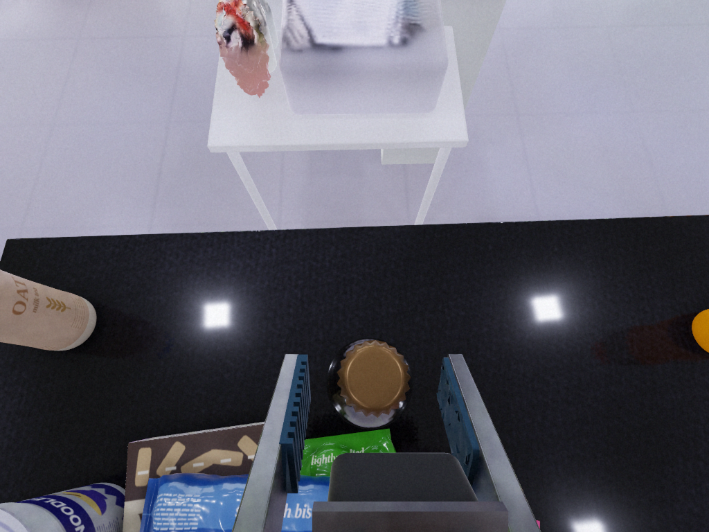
Sideways and up-down adjustment to point the claw at the surface at column 95, row 519? In mm, please. Positive means right and up. -> [-186, -161]
How far are you from the beige milk bottle at column 48, row 328? Measure from the fingertips. In mm, please. -> 295
depth of the surface at column 145, row 470
In mm, please. -> 280
How far away from the fingertips is the surface at column 25, row 294? In mm, please. -> 283
Tell me how to nudge the arm so it's aiming right at the surface at column 145, row 470. In mm, please. Use signs: + is right and up. -> [-167, -157]
How far must the end effector move forward until its tips are level with the surface at column 95, row 519? In mm, please. -> 34
